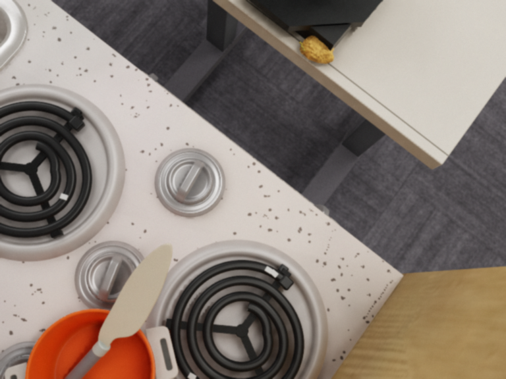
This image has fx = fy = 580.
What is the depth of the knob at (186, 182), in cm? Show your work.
True size ≈ 5.6 cm
Edges: (154, 182), (225, 182)
Apparent size = 225 - 154 = 71 px
Distance = focal length · true size / apparent size = 580 · 5.6 / 71 = 45.7 cm
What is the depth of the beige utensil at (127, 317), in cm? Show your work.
True size ≈ 2.4 cm
Edges: (112, 307), (141, 326)
Apparent size = √((141 - 112)² + (326 - 307)²) = 35 px
Distance = focal length · true size / apparent size = 580 · 2.4 / 35 = 39.8 cm
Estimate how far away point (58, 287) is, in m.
0.441
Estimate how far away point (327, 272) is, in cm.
46.3
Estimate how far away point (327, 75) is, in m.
0.479
